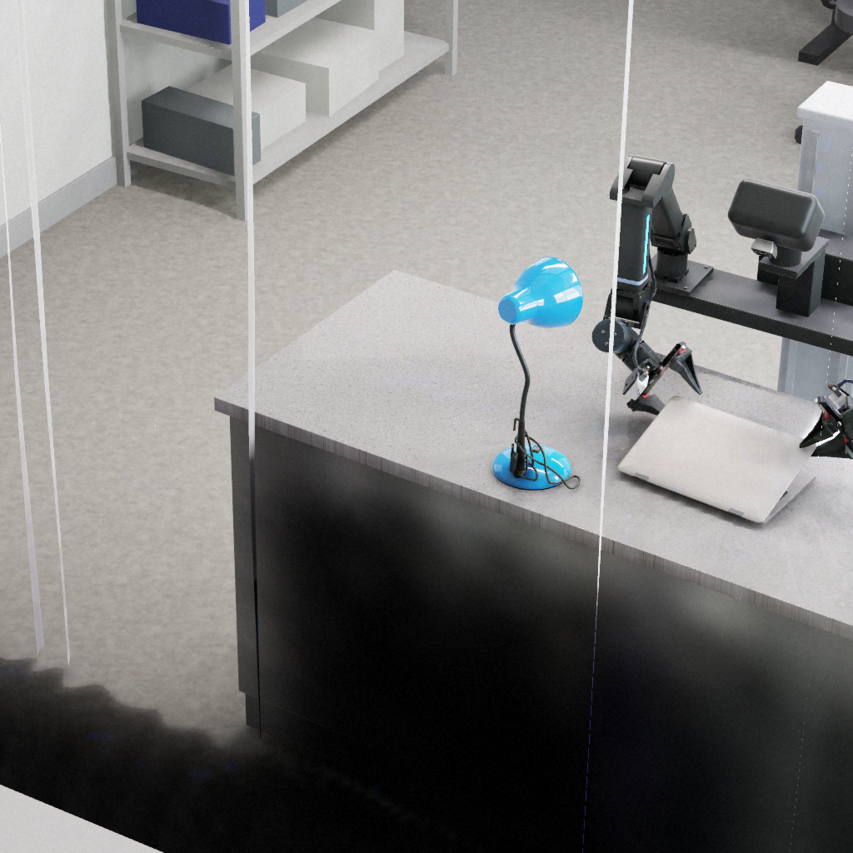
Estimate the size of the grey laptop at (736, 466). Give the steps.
True span ≈ 31.2 cm
Endpoints: (642, 434), (802, 489)
Span in pixels = √((802 − 642)² + (489 − 434)²) = 169 px
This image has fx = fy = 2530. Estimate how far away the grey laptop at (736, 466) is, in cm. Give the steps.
Distance from the camera = focal length × true span ÷ span in pixels = 2530 × 31.2 ÷ 169 = 467.1 cm
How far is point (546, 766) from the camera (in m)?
4.826
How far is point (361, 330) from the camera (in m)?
5.080
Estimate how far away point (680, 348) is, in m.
4.708
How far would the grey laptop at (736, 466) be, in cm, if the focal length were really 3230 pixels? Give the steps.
Distance from the camera = focal length × true span ÷ span in pixels = 3230 × 31.2 ÷ 169 = 596.3 cm
